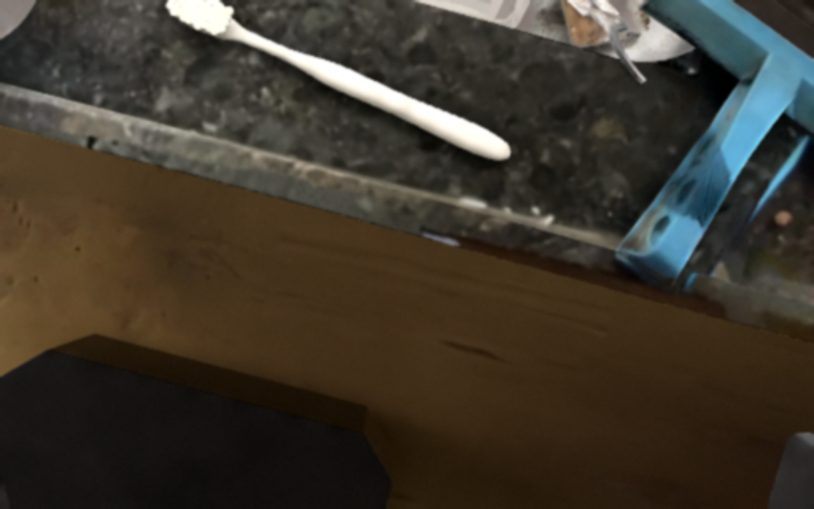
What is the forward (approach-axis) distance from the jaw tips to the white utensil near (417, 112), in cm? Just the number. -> 33.8
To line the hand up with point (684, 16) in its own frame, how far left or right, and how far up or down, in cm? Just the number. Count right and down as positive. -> 14.5, 3.1
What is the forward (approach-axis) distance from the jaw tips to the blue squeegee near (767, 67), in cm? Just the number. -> 33.1
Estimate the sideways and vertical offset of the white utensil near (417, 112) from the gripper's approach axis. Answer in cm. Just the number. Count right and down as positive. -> 1.3, 7.7
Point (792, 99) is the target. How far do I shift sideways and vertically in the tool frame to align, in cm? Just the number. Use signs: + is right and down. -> 19.8, 6.6
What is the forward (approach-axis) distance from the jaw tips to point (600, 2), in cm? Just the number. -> 40.5
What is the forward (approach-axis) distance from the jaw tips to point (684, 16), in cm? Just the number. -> 34.4
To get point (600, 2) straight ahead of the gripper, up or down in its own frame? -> down
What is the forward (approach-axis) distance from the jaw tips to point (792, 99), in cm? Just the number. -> 32.3
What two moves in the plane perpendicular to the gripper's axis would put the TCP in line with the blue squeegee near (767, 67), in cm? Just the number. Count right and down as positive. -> 18.5, 5.3
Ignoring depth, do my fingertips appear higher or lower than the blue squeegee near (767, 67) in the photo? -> lower
